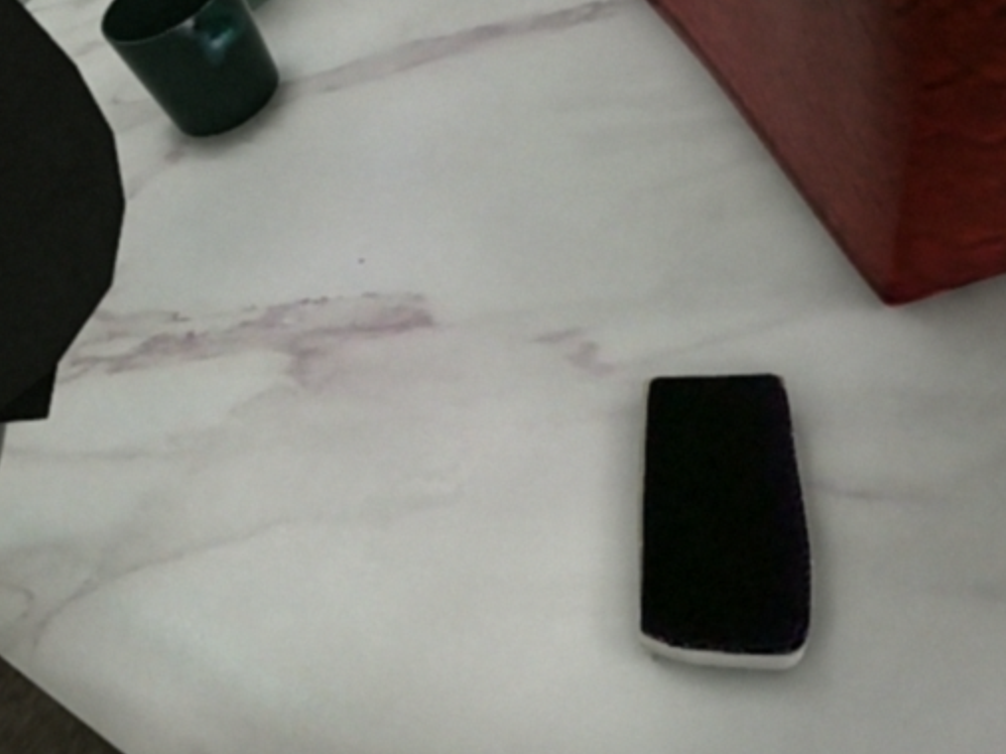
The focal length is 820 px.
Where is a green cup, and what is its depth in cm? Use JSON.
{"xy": [223, 60], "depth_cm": 53.7}
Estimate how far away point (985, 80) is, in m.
0.26
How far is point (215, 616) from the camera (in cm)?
37.3
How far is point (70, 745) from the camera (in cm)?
118.7
